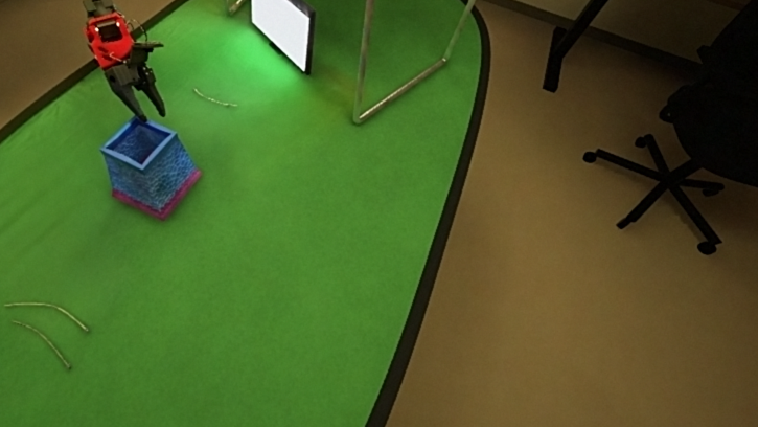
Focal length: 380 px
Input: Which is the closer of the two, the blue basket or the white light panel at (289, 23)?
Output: blue basket
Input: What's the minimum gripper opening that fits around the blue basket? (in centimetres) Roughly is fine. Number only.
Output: 18
